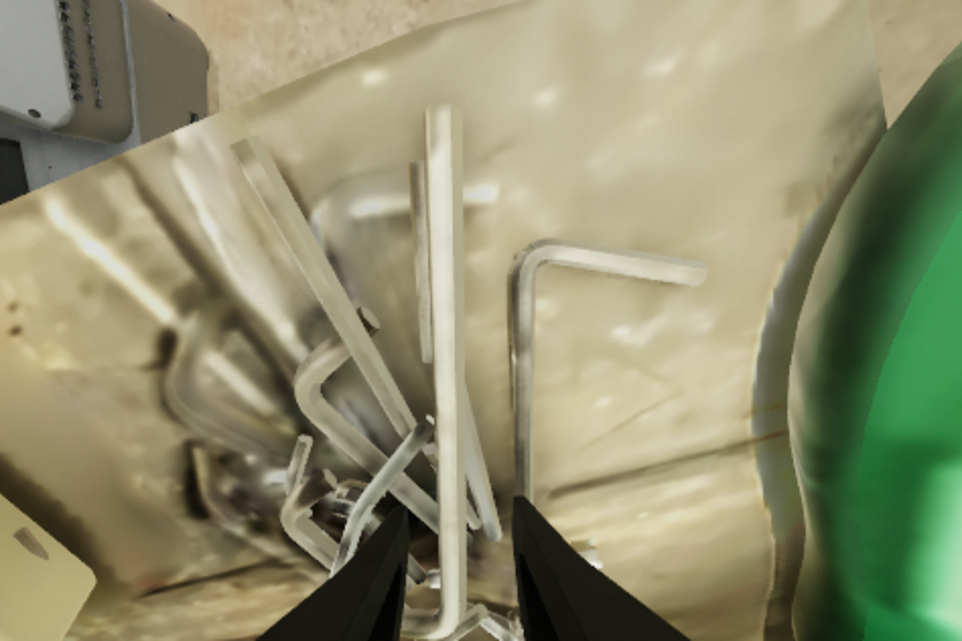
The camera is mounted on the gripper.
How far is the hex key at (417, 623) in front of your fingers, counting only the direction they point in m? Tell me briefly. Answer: 0.01 meters from the fingertips.
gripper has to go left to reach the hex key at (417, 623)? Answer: yes
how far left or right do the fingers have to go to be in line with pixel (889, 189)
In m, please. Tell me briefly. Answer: Looks like 0.10 meters right.
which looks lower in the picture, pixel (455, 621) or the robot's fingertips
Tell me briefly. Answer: Pixel (455, 621) is lower in the picture.
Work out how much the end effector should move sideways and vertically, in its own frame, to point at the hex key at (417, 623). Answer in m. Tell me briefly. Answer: You'd move 0.02 meters left and 0.06 meters down.
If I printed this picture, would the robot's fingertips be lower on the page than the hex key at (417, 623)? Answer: No.
